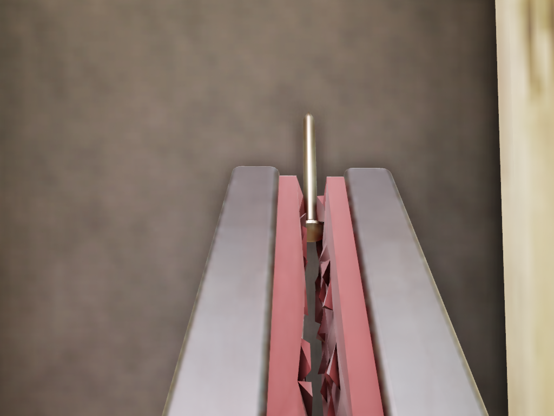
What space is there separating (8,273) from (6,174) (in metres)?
0.01

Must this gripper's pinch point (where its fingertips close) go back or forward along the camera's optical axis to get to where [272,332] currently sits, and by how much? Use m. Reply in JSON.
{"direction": "back", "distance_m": 0.029}

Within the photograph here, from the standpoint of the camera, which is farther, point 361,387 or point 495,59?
point 495,59

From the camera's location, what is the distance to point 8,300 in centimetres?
9.4

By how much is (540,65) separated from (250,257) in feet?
0.14

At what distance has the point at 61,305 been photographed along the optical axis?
9.4cm

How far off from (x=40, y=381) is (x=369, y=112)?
65mm

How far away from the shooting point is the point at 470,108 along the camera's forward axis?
0.10 meters

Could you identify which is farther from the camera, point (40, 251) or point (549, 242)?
point (40, 251)

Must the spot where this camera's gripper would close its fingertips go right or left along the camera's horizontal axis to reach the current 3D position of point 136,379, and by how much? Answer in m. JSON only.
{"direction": "left", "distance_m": 0.025}

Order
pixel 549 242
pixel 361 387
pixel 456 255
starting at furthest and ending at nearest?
pixel 456 255 → pixel 549 242 → pixel 361 387

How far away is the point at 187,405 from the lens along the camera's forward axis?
0.04 m

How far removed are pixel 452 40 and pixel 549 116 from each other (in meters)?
0.03

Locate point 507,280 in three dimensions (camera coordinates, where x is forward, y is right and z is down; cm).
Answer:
(7.2, 2.7, 0.9)

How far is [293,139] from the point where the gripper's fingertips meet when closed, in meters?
0.02

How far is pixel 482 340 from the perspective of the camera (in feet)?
0.31

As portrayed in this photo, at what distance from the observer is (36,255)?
0.10m

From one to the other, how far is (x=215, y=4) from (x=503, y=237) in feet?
0.18

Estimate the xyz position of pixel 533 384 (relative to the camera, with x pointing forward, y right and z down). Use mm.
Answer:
(71, 29, 20)

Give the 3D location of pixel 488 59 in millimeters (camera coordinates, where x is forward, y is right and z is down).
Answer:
(95, 32, -23)

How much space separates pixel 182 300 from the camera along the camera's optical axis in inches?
3.70

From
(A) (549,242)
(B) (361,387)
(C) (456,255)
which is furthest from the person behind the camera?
(C) (456,255)

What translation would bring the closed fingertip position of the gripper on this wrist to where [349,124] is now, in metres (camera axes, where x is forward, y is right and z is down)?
(0.020, 0.007, -0.016)

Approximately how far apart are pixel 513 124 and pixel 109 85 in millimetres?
59

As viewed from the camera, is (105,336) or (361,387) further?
(105,336)

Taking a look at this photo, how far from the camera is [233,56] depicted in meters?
0.10

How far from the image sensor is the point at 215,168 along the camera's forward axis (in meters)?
0.10
